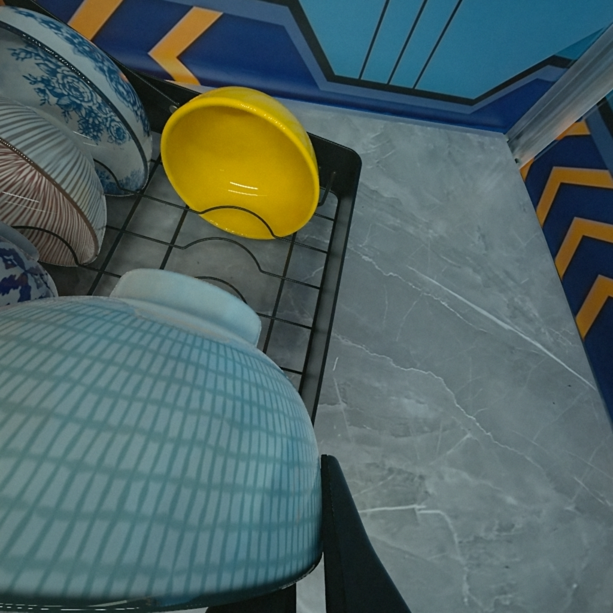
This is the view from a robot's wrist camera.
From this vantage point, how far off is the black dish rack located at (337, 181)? Roughly 27.2 cm from the viewpoint.
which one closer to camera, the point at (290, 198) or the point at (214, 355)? It looks like the point at (214, 355) is nearer.
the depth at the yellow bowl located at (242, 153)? Depth: 24.7 cm.
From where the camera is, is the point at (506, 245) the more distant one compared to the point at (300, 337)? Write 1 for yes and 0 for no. 1
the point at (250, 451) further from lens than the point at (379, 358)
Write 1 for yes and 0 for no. 0
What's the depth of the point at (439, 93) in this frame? The point at (439, 93) sits about 38.6 cm away.
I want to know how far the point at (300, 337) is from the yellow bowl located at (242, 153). It's about 16.0 cm.
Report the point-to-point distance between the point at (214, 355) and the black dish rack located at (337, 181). Just about 24.8 cm.
